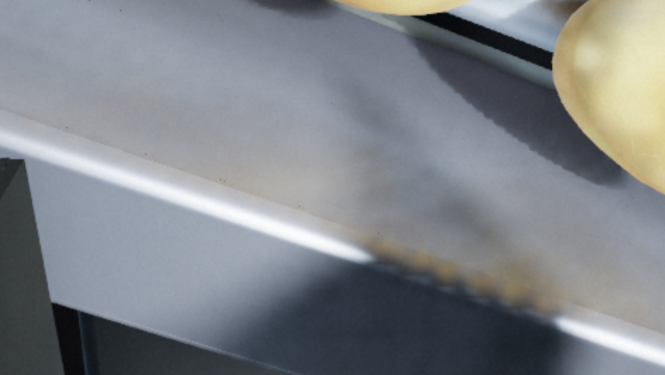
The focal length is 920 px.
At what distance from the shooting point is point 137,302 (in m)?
0.125

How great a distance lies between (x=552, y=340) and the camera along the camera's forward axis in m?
0.126

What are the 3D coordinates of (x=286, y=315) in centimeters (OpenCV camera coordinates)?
(-0.6, 1.7, 12.6)

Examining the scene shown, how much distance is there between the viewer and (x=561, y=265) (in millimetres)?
134

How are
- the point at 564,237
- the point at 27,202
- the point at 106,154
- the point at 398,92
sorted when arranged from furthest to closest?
the point at 398,92 → the point at 564,237 → the point at 106,154 → the point at 27,202

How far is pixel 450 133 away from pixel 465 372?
4.3 centimetres

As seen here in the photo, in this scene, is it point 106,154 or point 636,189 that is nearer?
point 106,154

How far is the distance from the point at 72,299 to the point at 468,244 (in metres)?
0.055

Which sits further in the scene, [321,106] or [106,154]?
[321,106]

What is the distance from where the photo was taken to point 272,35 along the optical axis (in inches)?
6.33

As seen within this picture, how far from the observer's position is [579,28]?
13.9 cm

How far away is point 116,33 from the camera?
0.139m

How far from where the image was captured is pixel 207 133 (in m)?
0.126

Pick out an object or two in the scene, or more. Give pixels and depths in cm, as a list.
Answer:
- potato (631, 52): 13.1 cm

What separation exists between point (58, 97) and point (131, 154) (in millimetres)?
14

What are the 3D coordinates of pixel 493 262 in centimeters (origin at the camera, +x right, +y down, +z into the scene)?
(2.2, 1.0, 12.7)

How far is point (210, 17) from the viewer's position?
0.516 ft
